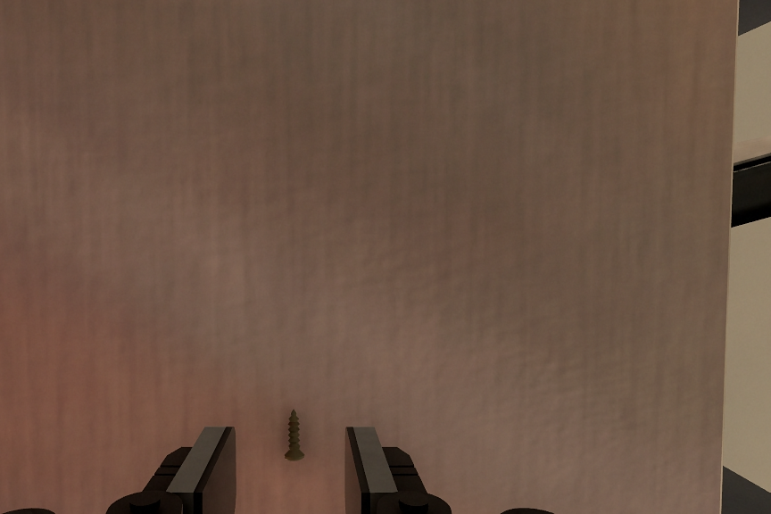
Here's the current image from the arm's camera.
lateral and vertical gripper move to pixel <235, 478> ... 1.3 centimeters to the left; 0.3 centimeters down.
end-effector offset to pixel <724, 382> ... 13.0 centimeters to the right; 1.1 centimeters up; 4.2 centimeters forward.
finger-to-screw gap ... 3.7 centimeters.
fingertip distance (pixel <296, 441>) ... 3.8 centimeters.
